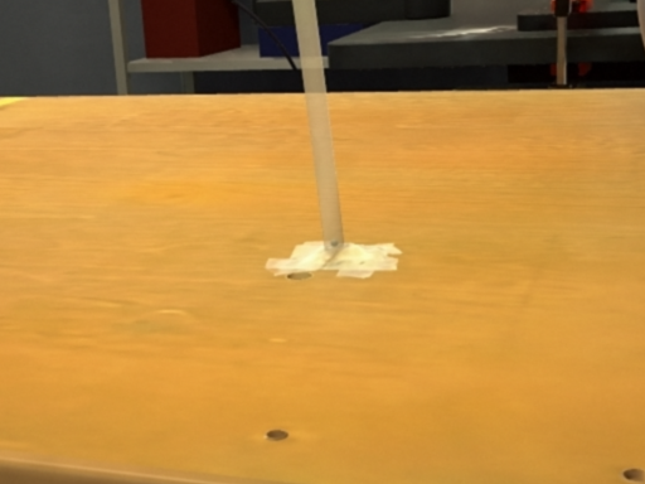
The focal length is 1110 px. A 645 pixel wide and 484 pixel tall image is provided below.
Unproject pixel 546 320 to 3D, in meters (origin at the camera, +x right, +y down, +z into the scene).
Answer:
(0.066, 0.023, 0.333)

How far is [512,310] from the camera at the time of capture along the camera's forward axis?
34.3 centimetres

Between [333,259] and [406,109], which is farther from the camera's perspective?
[406,109]

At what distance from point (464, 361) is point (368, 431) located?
5.1 cm

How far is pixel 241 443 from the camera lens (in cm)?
26.2

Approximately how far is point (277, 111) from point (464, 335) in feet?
1.507

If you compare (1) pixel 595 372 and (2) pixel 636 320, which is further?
(2) pixel 636 320

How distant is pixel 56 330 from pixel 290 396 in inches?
3.81

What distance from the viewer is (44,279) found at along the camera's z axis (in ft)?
1.322

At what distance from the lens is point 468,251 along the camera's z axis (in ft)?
1.343

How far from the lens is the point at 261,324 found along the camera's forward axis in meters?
0.343

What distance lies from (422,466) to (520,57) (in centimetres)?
61.5

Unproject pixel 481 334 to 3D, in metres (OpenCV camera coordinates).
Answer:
(0.046, 0.027, 0.324)

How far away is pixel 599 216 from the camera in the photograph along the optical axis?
44.8 centimetres

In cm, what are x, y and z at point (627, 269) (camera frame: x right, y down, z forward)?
(10.2, 0.9, 37.8)

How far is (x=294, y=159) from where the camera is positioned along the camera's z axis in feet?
1.958

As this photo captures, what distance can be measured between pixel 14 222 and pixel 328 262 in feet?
0.549

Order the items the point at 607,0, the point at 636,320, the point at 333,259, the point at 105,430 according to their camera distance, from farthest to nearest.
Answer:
the point at 607,0, the point at 333,259, the point at 636,320, the point at 105,430

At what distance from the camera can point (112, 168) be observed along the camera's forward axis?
60.1cm

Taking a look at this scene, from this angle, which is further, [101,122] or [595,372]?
[101,122]

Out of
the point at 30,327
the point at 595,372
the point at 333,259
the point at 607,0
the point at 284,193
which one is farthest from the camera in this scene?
the point at 607,0

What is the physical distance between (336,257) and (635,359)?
0.432 ft

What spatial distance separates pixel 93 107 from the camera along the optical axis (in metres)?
0.834
